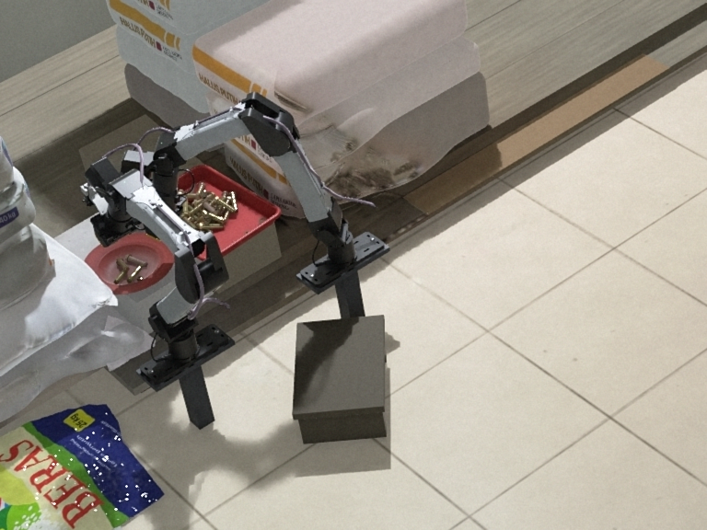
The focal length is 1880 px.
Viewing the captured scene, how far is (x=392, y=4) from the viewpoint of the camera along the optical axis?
14.947 ft

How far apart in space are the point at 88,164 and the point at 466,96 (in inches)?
38.20

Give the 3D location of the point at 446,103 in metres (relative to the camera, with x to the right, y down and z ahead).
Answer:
(0.230, -0.398, 4.632)

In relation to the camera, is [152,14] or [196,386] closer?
[196,386]

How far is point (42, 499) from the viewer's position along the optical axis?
406.7 cm

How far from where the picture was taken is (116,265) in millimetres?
4384

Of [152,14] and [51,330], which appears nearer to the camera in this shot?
[51,330]

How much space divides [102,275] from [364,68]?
2.585ft

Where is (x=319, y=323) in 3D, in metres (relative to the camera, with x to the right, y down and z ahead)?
(-0.076, 0.133, 4.269)

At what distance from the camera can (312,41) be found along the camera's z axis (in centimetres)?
447.5

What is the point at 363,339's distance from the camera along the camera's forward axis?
4.206 meters

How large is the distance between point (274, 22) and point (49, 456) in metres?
1.192

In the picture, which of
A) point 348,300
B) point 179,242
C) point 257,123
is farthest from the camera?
point 348,300

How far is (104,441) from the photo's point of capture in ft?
13.789

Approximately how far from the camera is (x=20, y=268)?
13.440 ft

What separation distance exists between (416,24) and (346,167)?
1.254 feet

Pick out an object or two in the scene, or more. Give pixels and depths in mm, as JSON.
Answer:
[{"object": "dark grey-brown box", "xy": [322, 403], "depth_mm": 4066}]

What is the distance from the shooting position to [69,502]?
405.6cm
